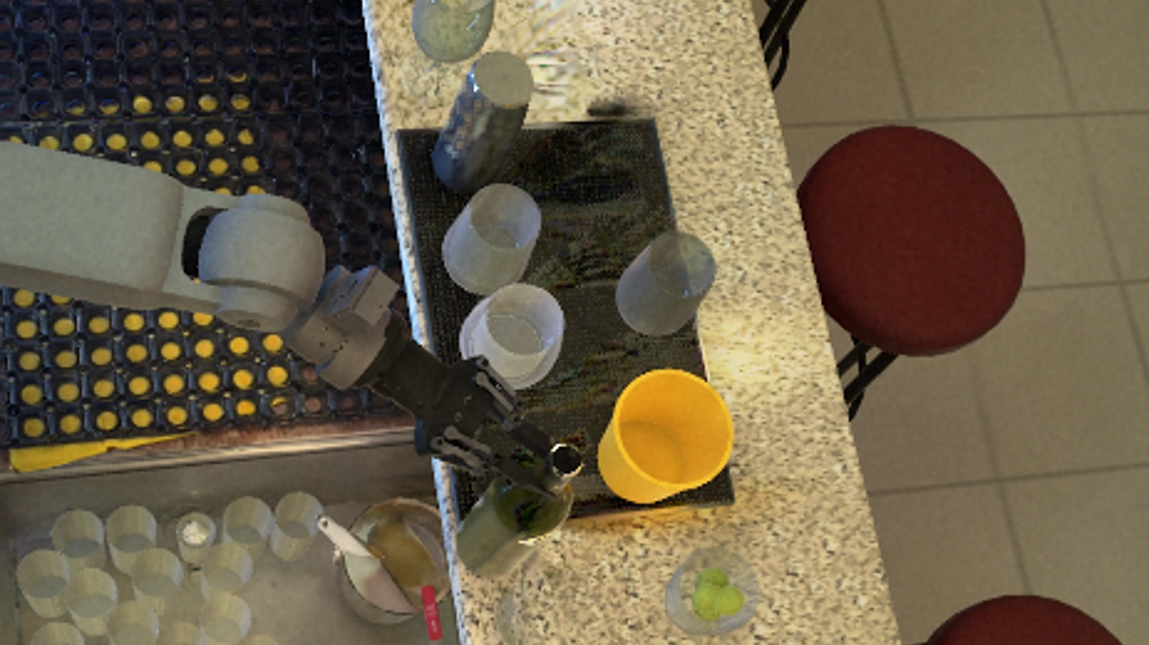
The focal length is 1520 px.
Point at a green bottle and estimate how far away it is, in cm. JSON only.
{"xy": [522, 512], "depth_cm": 127.3}
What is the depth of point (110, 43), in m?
1.894
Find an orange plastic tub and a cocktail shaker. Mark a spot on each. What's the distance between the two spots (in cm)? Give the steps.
Orange plastic tub: at (641, 442), depth ≈ 158.3 cm
Cocktail shaker: at (485, 140), depth ≈ 152.1 cm
Offset in the image plane ≈ 34.5 cm
Depth offset = 158.3 − 152.1 = 6.2 cm
Distance = √(offset in the image plane² + depth offset²) = √(34.5² + 6.2²) = 35.1 cm
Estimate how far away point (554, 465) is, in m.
1.190
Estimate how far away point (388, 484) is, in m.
2.077
